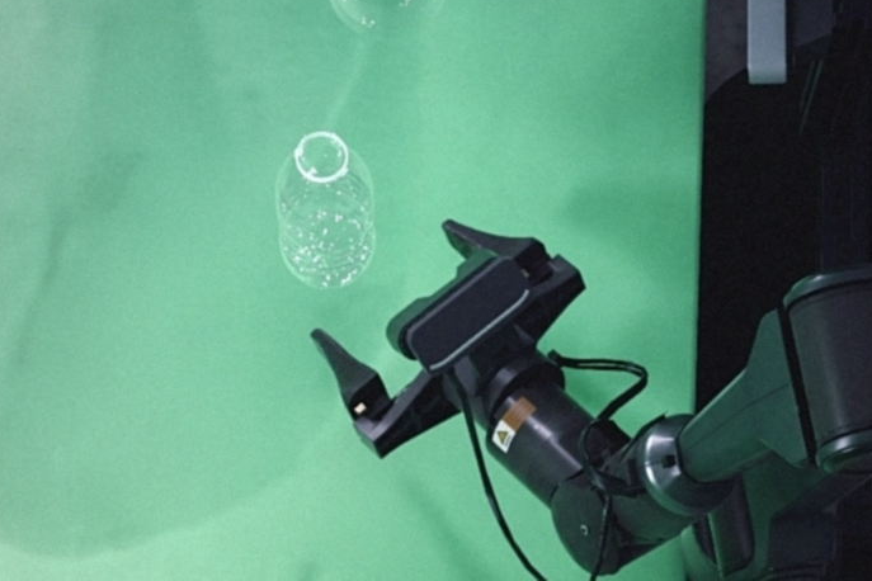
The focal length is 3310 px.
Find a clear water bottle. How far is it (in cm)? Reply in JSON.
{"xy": [342, 185], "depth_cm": 196.7}
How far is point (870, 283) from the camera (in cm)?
166.4
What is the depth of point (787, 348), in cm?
170.1
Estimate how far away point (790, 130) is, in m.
2.742
